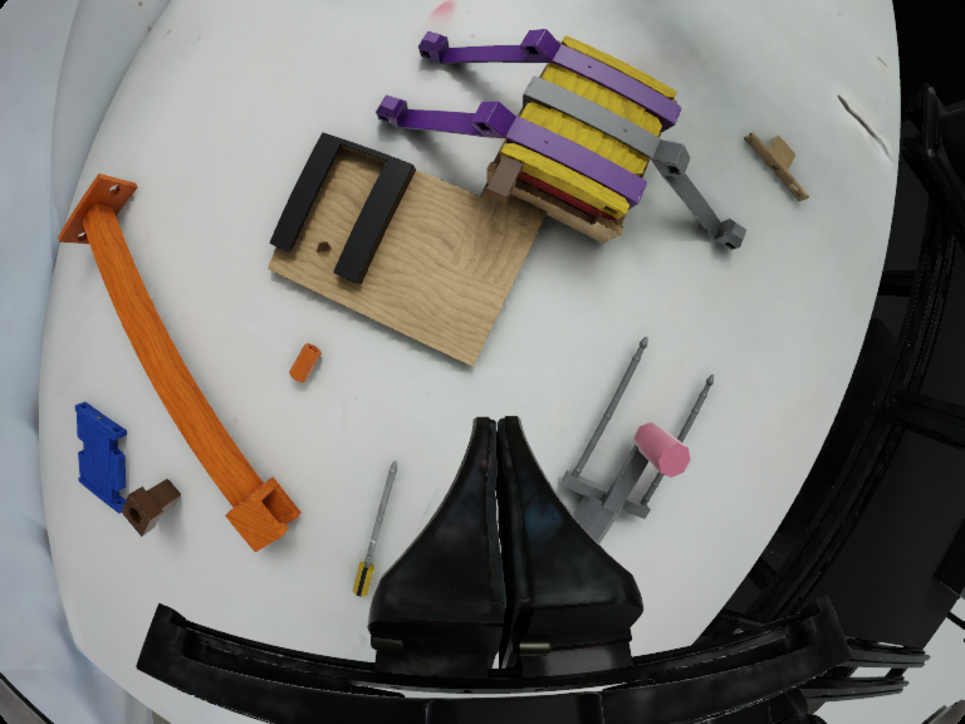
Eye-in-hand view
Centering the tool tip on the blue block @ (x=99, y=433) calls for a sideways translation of 34 cm to the left.
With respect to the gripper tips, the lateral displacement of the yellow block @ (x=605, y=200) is 6 cm to the right.
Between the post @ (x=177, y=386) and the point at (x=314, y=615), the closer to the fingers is the post @ (x=177, y=386).
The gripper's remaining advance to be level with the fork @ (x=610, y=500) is 5 cm.
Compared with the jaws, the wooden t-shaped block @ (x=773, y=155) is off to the right.
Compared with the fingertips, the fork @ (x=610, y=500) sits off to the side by 7 cm to the right.
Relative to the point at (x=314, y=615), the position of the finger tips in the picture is higher.
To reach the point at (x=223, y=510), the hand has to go left.
